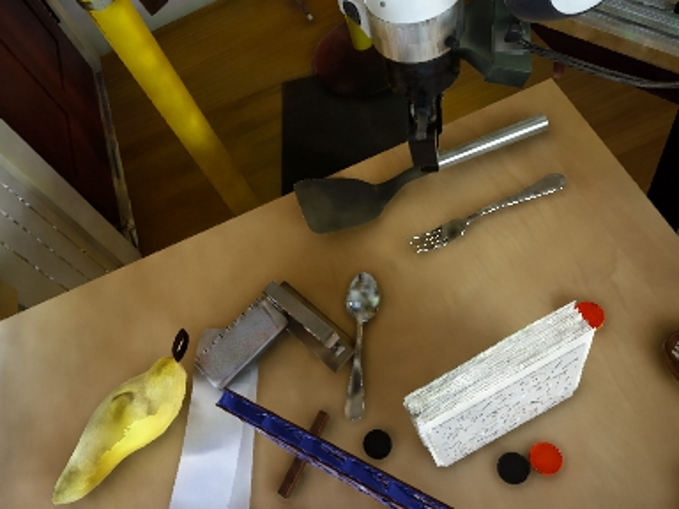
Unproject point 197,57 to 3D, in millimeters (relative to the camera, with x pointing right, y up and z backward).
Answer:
(-510, 707, -2174)

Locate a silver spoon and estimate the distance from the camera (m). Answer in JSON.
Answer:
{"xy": [361, 303], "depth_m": 0.757}

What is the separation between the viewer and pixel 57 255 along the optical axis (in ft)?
4.389

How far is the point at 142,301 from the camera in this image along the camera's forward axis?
0.833 metres

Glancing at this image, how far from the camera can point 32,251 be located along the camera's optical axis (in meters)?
1.232

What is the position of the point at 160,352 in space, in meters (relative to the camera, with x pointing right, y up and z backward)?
(-0.234, -0.128, -0.789)

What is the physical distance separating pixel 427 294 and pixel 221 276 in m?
0.276

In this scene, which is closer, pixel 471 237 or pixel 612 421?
pixel 612 421

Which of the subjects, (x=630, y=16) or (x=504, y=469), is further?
(x=630, y=16)

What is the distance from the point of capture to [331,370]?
0.726m

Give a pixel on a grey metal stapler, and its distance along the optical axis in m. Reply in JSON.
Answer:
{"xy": [343, 347], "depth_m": 0.733}

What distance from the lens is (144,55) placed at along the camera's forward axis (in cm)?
95.9

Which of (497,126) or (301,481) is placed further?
(497,126)

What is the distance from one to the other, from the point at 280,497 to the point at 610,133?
1.386 meters

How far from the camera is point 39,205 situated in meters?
1.348

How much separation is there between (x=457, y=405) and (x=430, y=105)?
0.297 m

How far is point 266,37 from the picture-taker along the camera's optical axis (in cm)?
213.8

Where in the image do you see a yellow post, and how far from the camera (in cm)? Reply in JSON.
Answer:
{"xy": [112, 22], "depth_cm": 89.2}

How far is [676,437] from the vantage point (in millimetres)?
619

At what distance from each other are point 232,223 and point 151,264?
130 mm
